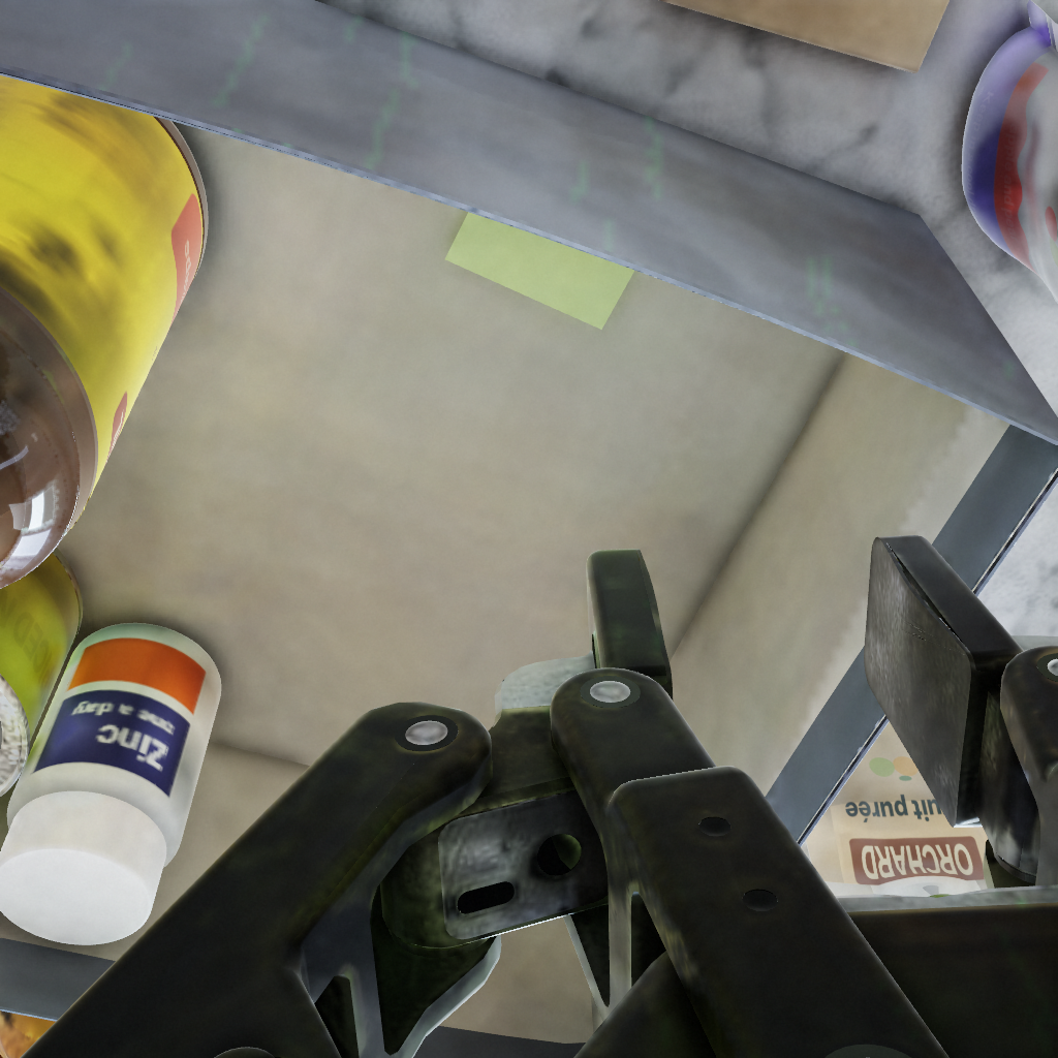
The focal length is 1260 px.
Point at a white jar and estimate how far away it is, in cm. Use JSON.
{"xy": [139, 743], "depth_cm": 38.6}
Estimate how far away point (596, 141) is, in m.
0.29
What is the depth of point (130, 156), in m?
0.29
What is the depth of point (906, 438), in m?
0.33
